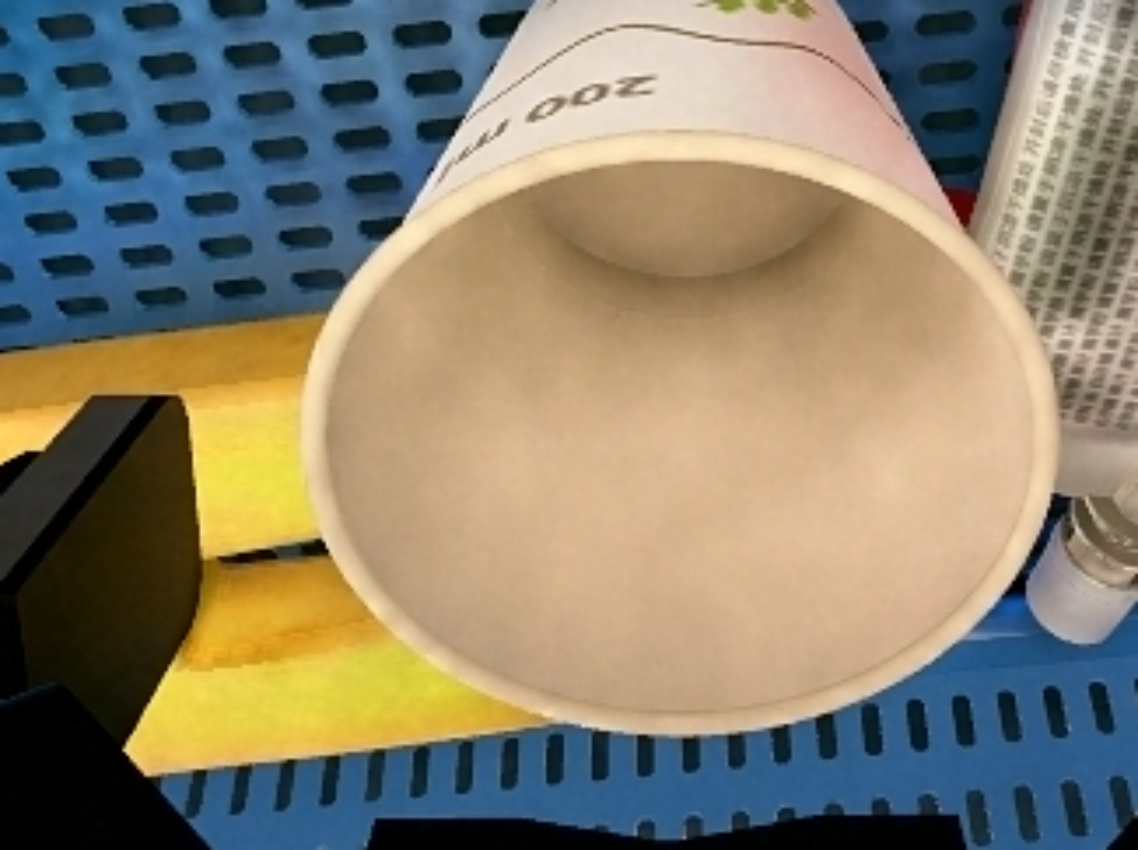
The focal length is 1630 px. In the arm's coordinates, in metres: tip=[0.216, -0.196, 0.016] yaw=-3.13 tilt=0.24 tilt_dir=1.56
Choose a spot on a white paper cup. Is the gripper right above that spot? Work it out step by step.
White paper cup: at (730, 477)
Spot straight below the gripper: (682, 95)
Error right in the picture: about 0.007 m
Error up in the picture: about -0.033 m
Picture right, in the arm's axes = (cos(yaw), sin(yaw)) = (cos(-3.13), sin(-3.13)) = (-1.000, -0.012)
Picture up, in the arm's axes = (-sin(yaw), cos(yaw)) = (0.012, -1.000)
Move = error right * picture right + error up * picture up = 0.007 * (-1.000, -0.012) + (-0.033) * (0.012, -1.000) = (-0.007, 0.033) m
Target = tip + move = (0.216, -0.196) + (-0.007, 0.033) = (0.209, -0.163) m
Length of the move = sqrt((-0.007)^2 + 0.033^2) = 0.034 m
Lined up (within 0.02 m)? 0.034 >= 0.02, so no
